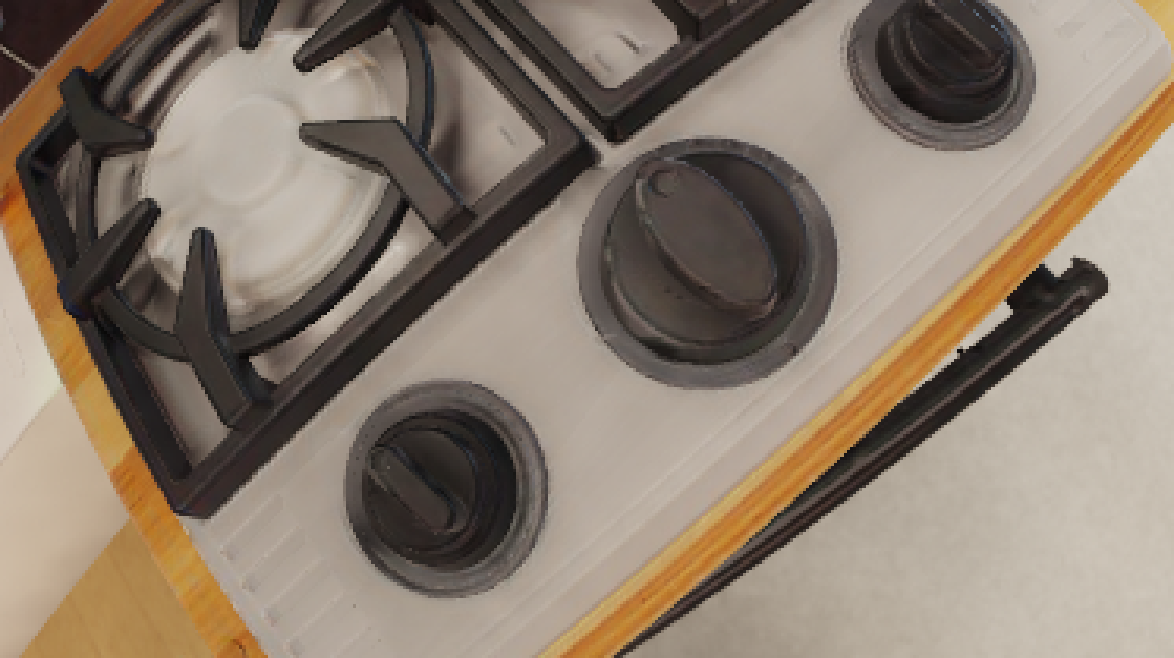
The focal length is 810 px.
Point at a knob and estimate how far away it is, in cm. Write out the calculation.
Pixel: (700, 253)
Endpoints: (705, 151), (705, 365)
Apparent size = 365 - 151 = 214 px
True size ≈ 4.6 cm
Depth = focal length × true size / apparent size = 810 × 4.6 / 214 = 17.4 cm
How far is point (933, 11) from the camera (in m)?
0.17
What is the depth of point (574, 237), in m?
0.18
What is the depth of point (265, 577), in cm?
17.3
